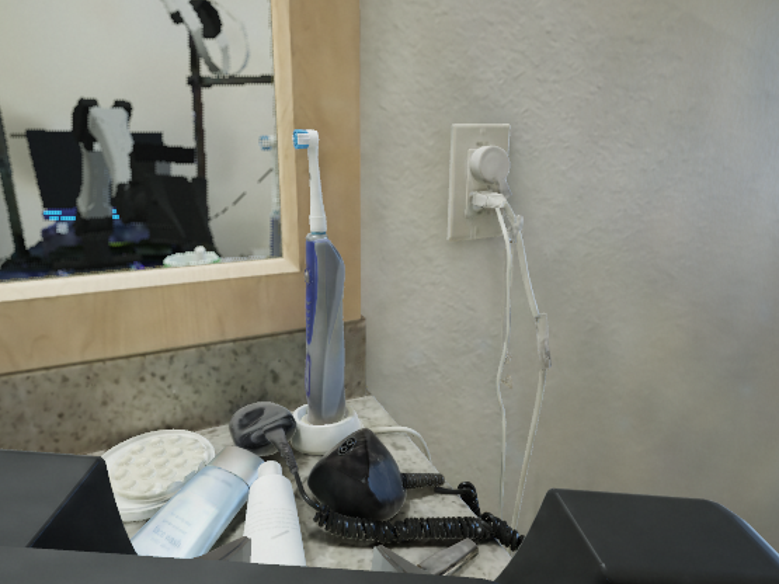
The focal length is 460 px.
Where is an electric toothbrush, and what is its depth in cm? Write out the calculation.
Pixel: (324, 357)
Opposite edges: (324, 234), (324, 425)
Size in pixels = 425 - 234 = 191 px
True size ~ 15.5 cm
Distance = focal length * true size / size in pixels = 460 * 15.5 / 191 = 37.3 cm
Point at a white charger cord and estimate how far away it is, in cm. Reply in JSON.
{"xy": [493, 197], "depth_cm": 43.3}
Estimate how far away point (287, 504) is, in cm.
28.4
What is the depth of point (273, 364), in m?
0.412
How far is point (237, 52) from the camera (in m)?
0.357
